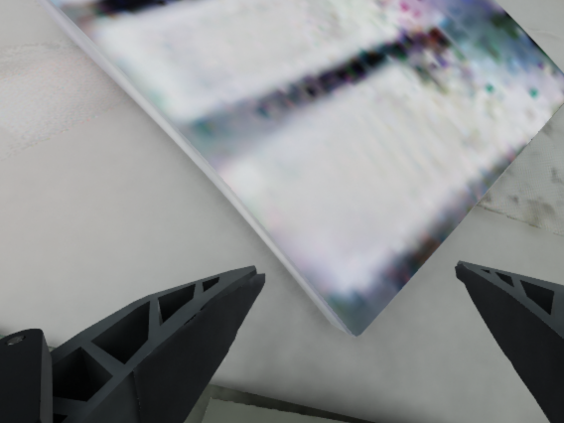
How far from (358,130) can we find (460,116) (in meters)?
0.063

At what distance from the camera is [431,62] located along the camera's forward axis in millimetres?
166

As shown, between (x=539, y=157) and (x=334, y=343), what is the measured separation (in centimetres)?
22.4

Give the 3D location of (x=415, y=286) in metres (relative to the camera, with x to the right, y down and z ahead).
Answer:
(0.093, 0.050, 0.184)

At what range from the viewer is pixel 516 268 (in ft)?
0.591

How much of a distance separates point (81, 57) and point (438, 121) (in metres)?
0.243

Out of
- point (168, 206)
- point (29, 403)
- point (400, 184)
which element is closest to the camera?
point (29, 403)

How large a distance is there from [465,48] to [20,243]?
0.280 m

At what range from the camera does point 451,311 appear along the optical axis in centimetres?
17.7

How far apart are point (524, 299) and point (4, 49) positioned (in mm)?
325

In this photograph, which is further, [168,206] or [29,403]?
[168,206]

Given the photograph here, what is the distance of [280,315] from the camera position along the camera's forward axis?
0.615 ft

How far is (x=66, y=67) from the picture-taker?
24.8cm

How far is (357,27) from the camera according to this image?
0.593 ft

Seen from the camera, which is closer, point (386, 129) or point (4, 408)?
point (4, 408)

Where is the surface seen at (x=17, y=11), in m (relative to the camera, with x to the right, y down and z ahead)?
(-0.166, -0.139, 0.264)

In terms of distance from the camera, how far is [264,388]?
17.7 centimetres

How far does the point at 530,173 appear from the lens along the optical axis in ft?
0.657

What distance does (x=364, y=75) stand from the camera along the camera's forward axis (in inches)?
6.57

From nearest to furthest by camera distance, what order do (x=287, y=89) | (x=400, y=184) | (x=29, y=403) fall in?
(x=29, y=403) < (x=400, y=184) < (x=287, y=89)

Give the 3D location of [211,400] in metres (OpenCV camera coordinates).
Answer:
(-0.024, 0.082, 0.149)

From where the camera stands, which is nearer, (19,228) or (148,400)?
(148,400)

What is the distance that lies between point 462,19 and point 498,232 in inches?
5.94
